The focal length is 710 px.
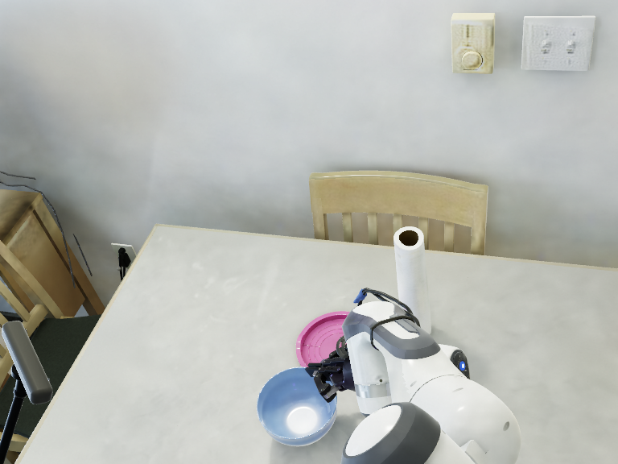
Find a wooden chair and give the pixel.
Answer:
(372, 197)

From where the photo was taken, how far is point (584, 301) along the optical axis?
4.822ft

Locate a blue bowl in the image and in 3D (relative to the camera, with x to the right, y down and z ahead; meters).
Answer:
(286, 395), at (-0.044, 0.315, 1.373)

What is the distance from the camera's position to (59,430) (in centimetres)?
145.8

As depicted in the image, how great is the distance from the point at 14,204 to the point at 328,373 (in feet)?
4.172

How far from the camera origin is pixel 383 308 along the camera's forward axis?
3.442 ft

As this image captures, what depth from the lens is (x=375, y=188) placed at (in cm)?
165.7

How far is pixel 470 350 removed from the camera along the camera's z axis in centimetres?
143.3

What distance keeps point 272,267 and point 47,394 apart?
708 millimetres

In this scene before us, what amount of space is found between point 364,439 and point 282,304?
0.946 metres

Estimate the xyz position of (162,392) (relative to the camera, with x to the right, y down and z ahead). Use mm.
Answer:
(-305, 335, 1482)

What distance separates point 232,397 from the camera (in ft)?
4.743

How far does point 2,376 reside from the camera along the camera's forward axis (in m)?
1.930

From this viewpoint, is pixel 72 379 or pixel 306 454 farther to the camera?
pixel 72 379

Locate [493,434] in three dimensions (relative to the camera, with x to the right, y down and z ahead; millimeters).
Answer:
(187, 205, 718)

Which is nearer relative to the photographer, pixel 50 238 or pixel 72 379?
pixel 72 379

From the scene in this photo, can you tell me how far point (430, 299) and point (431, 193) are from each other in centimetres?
24.5

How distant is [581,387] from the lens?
1336 millimetres
